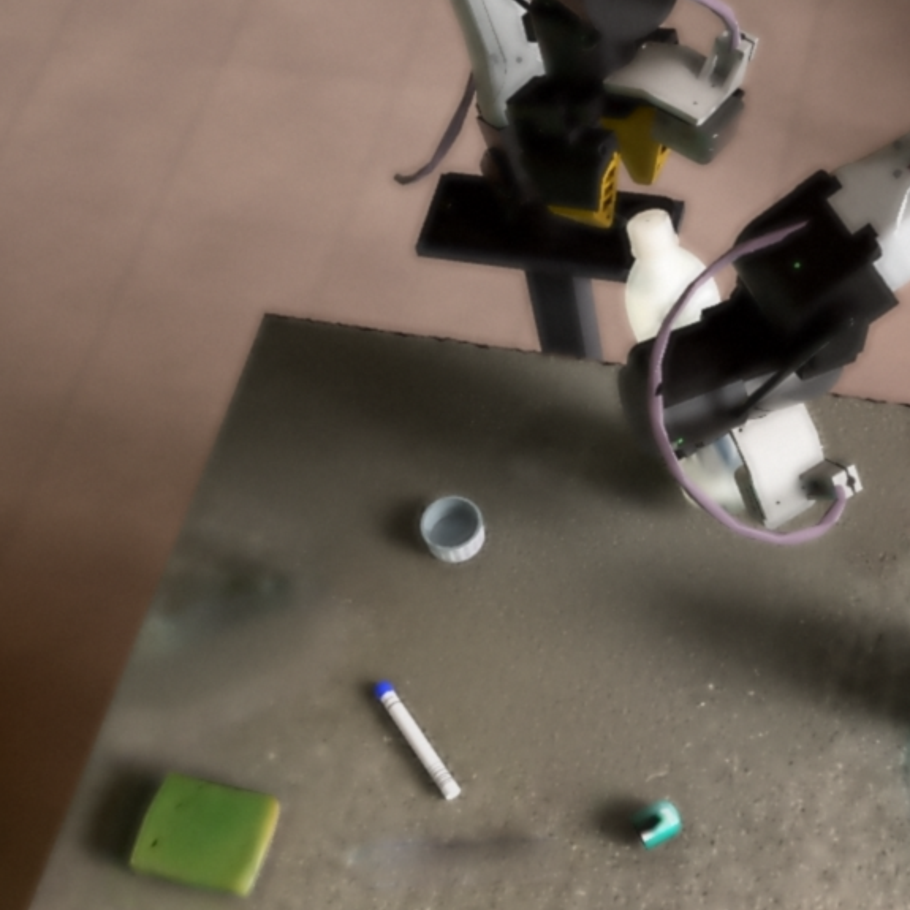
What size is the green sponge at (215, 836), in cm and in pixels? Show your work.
Physical size: about 9.0 cm
Opposite edges: (144, 817), (267, 851)
Size in the image = sqrt((267 - 144)^2 + (851 - 817)^2) = 128 px
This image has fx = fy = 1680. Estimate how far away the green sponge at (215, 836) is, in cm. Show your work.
Distance from the camera = focal length * physical size / size in the image = 1680 * 9.0 / 128 = 118.1 cm
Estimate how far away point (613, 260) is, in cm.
133.6
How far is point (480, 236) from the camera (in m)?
1.369
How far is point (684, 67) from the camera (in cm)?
98.8
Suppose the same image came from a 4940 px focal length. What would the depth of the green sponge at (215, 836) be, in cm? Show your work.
Distance from the camera = focal length * physical size / size in the image = 4940 * 9.0 / 128 = 347.3 cm
